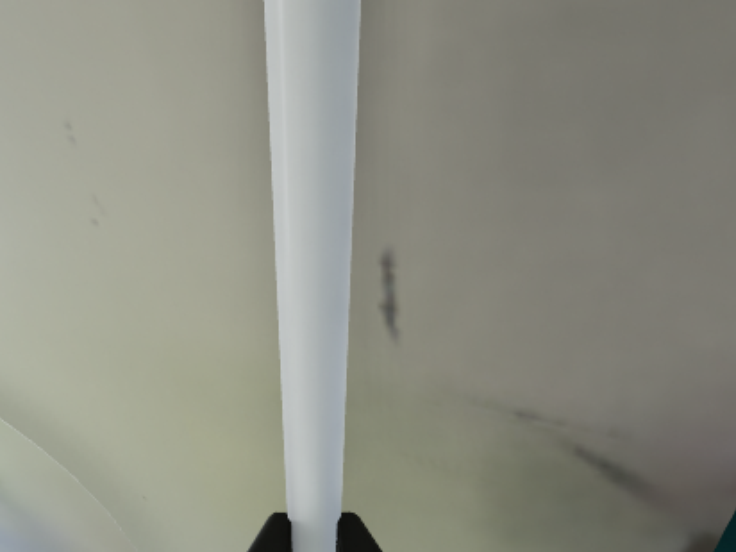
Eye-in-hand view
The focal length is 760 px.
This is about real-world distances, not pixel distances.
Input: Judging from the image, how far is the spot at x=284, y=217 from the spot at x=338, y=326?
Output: About 1.5 cm.
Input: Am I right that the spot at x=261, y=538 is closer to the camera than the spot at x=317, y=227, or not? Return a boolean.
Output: False
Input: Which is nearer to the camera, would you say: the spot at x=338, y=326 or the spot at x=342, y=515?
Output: The spot at x=338, y=326.
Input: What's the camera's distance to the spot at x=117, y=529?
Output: About 15.3 cm.
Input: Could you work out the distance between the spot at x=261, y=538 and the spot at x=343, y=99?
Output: About 6.1 cm.
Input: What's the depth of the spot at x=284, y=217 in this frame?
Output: About 7.0 cm.
